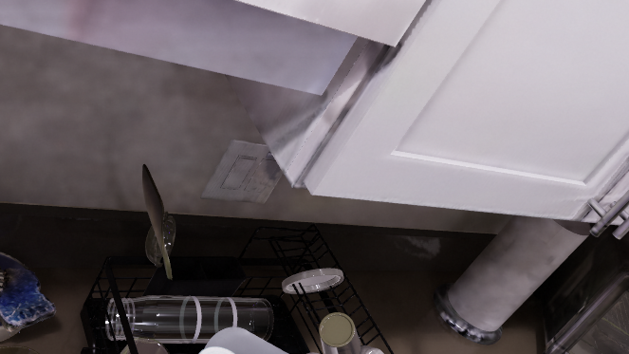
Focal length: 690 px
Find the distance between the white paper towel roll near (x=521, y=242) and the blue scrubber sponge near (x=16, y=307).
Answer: It comes to 87.5 cm.
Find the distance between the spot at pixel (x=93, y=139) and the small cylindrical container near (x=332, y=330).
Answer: It comes to 39.1 cm.
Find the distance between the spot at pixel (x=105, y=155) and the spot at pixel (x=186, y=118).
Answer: It comes to 11.9 cm.
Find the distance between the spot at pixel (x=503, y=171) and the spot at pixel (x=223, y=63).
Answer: It comes to 34.9 cm.
